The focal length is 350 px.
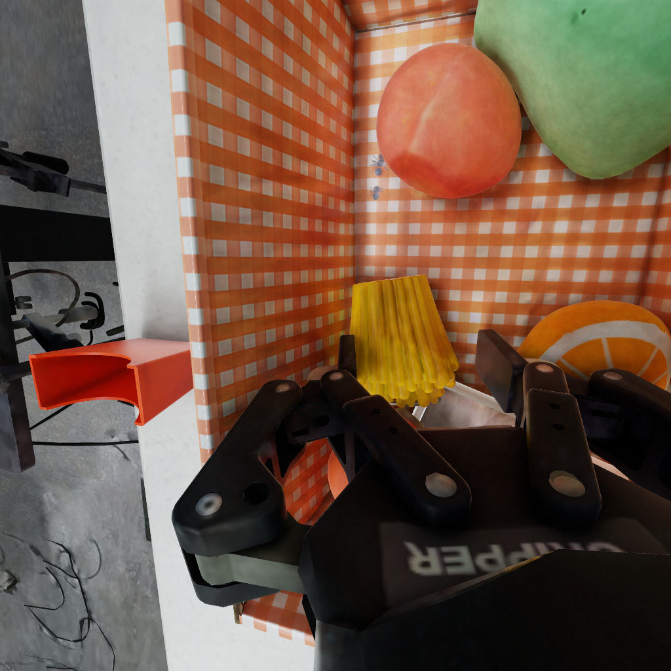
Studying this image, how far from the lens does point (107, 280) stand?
1351 mm

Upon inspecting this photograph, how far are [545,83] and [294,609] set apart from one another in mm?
207

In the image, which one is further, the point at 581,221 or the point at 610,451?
the point at 581,221

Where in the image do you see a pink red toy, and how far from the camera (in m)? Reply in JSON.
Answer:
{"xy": [463, 141], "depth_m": 0.117}

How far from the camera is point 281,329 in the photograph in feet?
0.449

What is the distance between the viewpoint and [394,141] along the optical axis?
11.9cm

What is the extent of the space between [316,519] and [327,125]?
0.178 m

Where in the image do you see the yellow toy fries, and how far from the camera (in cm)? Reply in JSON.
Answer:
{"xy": [421, 349], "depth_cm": 15.3}

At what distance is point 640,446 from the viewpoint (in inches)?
4.29

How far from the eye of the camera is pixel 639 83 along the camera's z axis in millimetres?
93

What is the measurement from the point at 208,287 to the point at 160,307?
0.151 meters

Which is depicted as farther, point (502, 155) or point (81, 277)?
point (81, 277)

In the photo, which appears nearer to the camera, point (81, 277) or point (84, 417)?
point (81, 277)

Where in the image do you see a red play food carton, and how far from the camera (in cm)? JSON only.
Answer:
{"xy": [82, 368], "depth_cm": 20.8}

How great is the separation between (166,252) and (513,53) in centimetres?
20.5

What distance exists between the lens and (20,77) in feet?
4.122

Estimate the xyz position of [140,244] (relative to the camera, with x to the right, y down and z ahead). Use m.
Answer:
(-0.129, -0.060, 0.229)

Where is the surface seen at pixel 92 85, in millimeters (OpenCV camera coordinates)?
(-831, -854, 1183)

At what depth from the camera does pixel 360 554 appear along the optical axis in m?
0.066

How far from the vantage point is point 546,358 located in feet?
0.455
